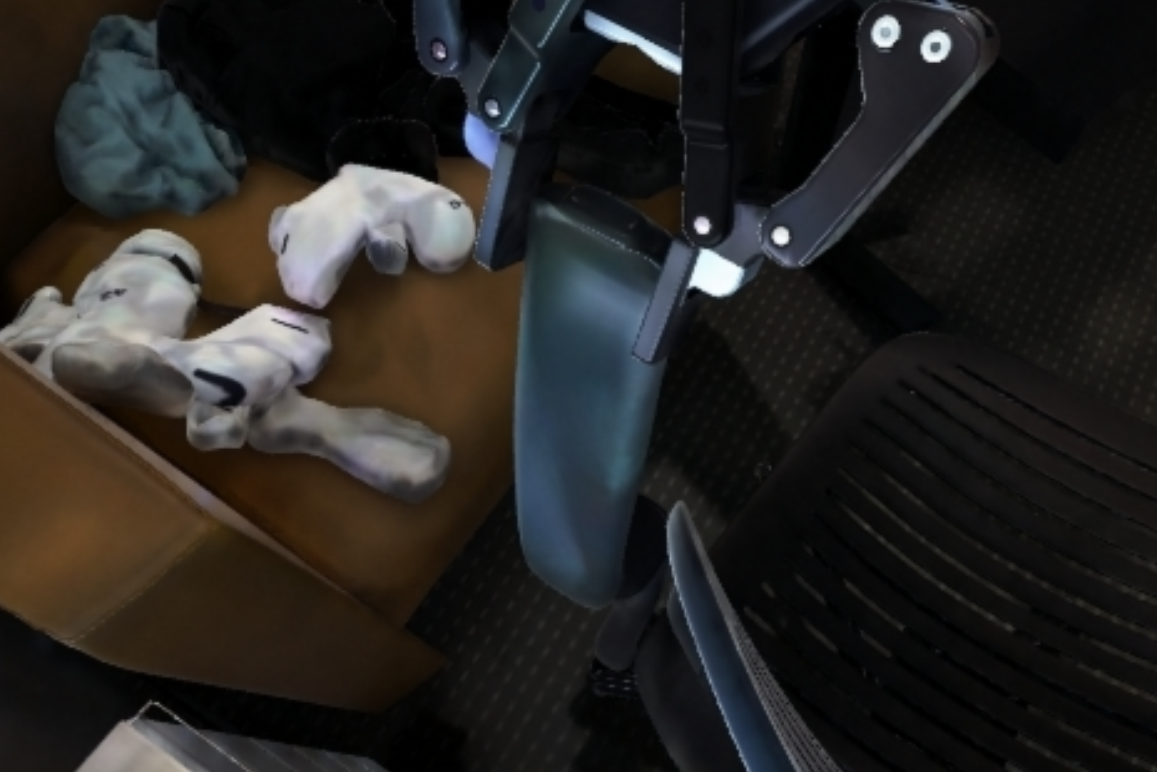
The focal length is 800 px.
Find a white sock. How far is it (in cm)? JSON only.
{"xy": [319, 262], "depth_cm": 67.6}
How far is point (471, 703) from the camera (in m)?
1.028
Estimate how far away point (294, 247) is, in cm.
68.5
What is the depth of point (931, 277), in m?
1.325
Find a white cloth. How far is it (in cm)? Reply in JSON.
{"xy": [242, 352], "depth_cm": 65.5}
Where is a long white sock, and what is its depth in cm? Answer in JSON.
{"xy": [419, 469], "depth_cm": 67.4}
